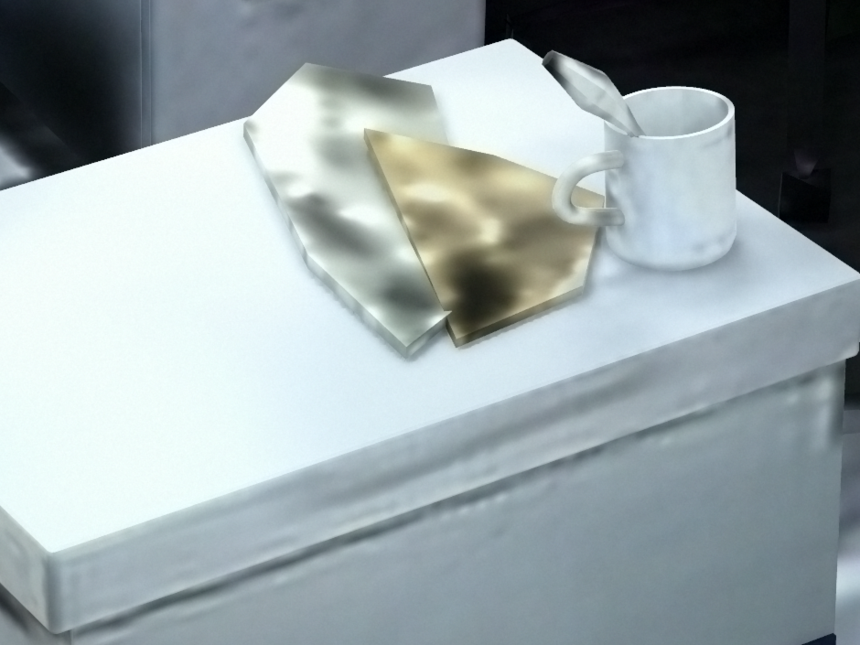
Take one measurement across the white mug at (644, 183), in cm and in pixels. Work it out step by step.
True size ~ 9.9 cm
Opposite edges: (644, 89), (644, 268)
Apparent size = 268 - 89 = 179 px
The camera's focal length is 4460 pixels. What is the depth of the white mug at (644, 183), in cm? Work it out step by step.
Distance = focal length * true size / apparent size = 4460 * 9.9 / 179 = 246.7 cm
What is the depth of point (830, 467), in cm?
244.9
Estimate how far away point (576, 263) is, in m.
2.40
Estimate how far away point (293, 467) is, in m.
2.24
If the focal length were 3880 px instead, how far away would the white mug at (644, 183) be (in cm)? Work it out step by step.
Distance = focal length * true size / apparent size = 3880 * 9.9 / 179 = 214.6 cm
